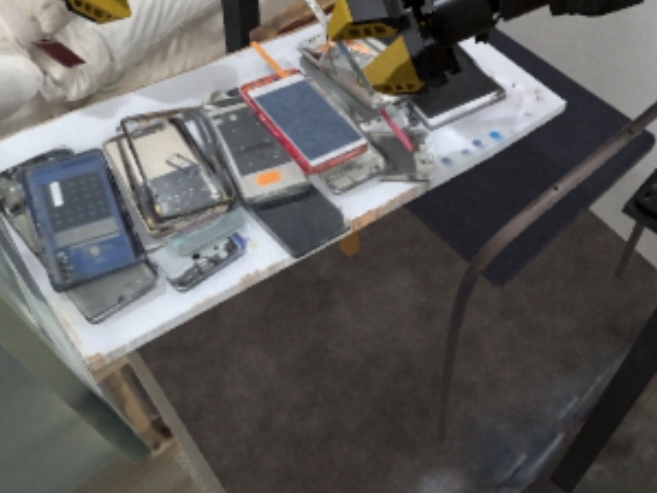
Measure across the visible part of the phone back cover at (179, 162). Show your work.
True size ~ 5.9 cm
Endpoints: (147, 177), (201, 154)
Apparent size = sqrt((201 - 147)**2 + (177 - 154)**2) = 59 px
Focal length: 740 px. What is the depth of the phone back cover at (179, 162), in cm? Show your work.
Depth = focal length * true size / apparent size = 740 * 5.9 / 59 = 74.0 cm
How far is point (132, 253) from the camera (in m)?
0.684
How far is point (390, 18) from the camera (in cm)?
62.4
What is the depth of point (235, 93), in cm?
87.2
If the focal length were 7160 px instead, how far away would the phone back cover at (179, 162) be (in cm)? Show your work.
Depth = focal length * true size / apparent size = 7160 * 5.9 / 59 = 716.0 cm
